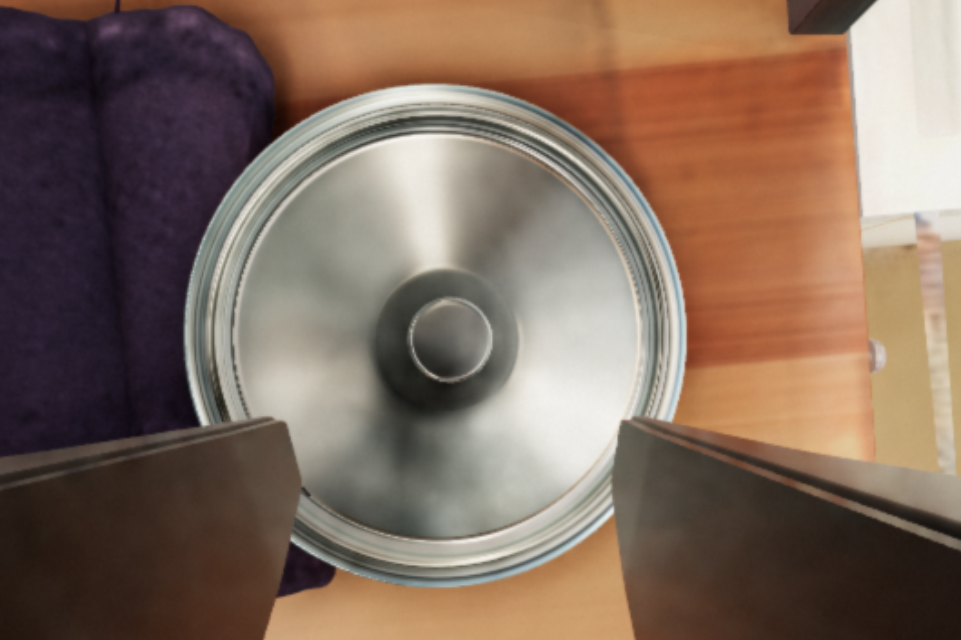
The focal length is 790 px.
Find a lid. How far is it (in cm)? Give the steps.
Location: (478, 293)
Opposite edges: (282, 134), (595, 529)
Span in the image = sqrt((595 - 282)**2 + (529 - 134)**2) = 504 px
Physical span ~ 9.4 cm
Depth = focal length * physical span / span in the image = 790 * 9.4 / 504 = 14.7 cm
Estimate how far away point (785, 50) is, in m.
0.155
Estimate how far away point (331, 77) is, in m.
0.155
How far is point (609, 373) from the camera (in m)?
0.156
